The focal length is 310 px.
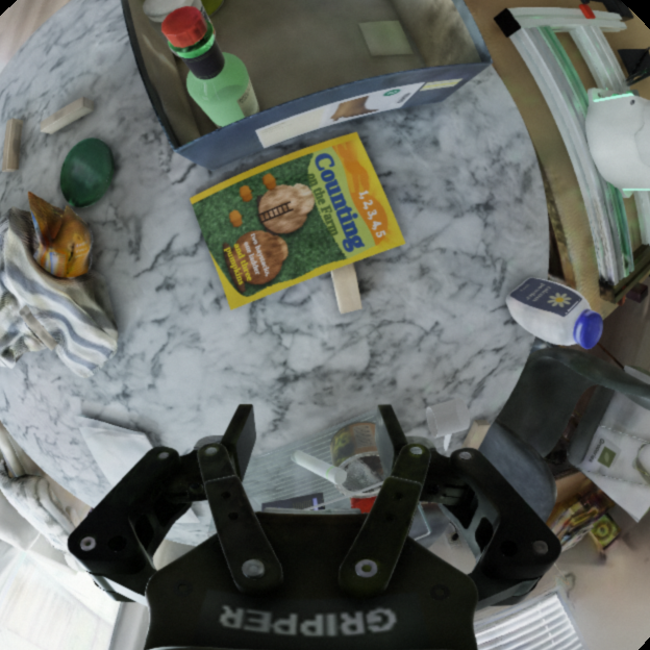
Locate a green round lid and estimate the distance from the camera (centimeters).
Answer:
(86, 168), 25.9 centimeters

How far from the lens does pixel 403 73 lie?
172mm

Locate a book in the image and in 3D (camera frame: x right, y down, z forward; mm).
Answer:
(286,202), at (-38, -124, 295)

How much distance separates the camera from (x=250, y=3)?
0.21 meters

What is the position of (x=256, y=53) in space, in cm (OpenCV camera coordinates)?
(-7.2, -29.8, 24.2)

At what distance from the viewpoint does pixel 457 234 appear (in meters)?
0.33

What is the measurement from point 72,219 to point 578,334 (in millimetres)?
560

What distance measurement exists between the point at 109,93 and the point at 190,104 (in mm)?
121

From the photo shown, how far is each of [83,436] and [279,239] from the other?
43.8 centimetres

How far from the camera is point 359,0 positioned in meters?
0.22

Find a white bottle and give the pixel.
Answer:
(533,313)

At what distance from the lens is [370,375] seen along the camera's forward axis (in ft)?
1.25

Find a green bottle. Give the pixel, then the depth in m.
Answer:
[214, 86], 0.168 m

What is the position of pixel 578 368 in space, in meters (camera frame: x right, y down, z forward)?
(0.568, 0.092, 0.526)

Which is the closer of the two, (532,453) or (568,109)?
(568,109)

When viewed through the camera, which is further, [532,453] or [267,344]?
[532,453]

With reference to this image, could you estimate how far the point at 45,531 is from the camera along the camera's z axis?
657mm

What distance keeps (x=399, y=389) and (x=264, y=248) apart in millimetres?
244

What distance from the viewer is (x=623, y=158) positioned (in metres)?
0.24

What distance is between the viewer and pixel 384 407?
0.14 metres

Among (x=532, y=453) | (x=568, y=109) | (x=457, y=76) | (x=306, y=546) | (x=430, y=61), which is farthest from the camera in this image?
(x=532, y=453)
